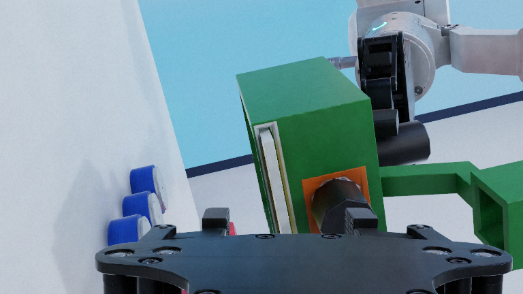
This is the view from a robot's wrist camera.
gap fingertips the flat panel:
40 mm
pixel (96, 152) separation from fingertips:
239 mm
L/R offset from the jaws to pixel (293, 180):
5 mm right
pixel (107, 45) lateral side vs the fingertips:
left
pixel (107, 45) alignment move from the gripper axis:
151 mm left and 95 mm up
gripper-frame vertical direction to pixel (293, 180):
up
